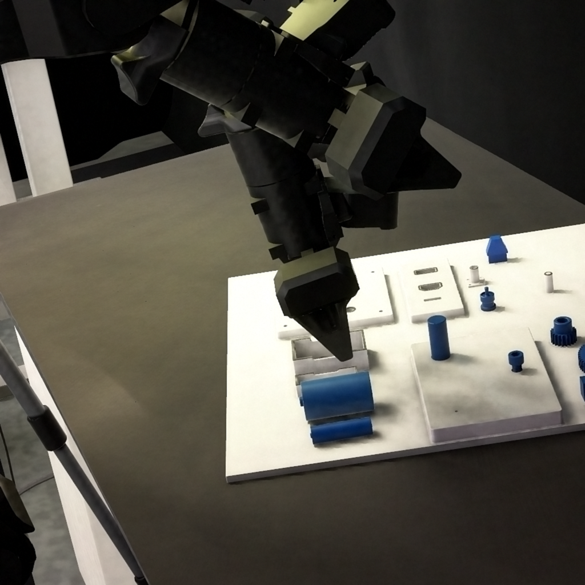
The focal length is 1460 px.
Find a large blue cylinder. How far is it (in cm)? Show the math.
Location: (319, 406)
Edge pixels: (299, 401), (371, 390)
Span in pixels = √((371 - 299)² + (401 - 390)²) = 73 px
True span ≈ 6.1 cm
Depth = focal length × true span / span in pixels = 1460 × 6.1 / 73 = 122.0 cm
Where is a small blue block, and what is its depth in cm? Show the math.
Location: (494, 245)
Edge pixels: (494, 236), (498, 262)
Span in pixels = √((498 - 494)² + (262 - 236)²) = 26 px
True span ≈ 2.7 cm
Depth = focal length × true span / span in pixels = 1460 × 2.7 / 26 = 151.6 cm
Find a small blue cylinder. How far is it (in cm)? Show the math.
Location: (331, 430)
Edge pixels: (310, 435), (371, 425)
Span in pixels = √((371 - 310)² + (435 - 425)²) = 62 px
True span ≈ 5.0 cm
Depth = focal length × true span / span in pixels = 1460 × 5.0 / 62 = 117.7 cm
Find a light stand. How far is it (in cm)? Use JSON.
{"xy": [12, 375], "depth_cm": 184.3}
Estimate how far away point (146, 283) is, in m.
1.546
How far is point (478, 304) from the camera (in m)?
1.369
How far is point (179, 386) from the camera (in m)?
1.326
